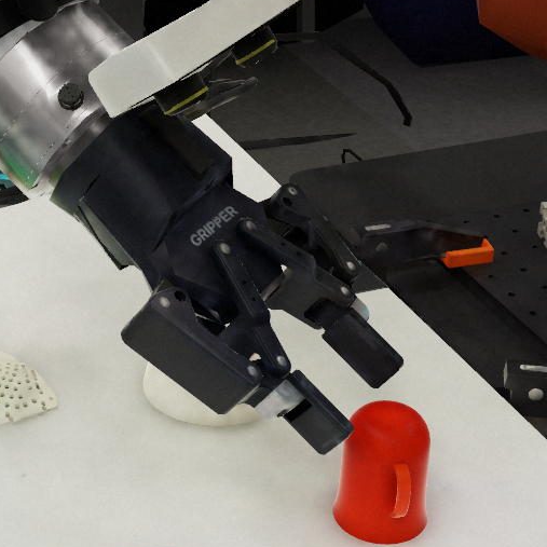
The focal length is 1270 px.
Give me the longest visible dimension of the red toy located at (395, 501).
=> 0.067 metres end to end.
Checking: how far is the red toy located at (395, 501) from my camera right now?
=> Its depth is about 0.583 metres.
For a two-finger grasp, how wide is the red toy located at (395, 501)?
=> Around 0.041 metres across.
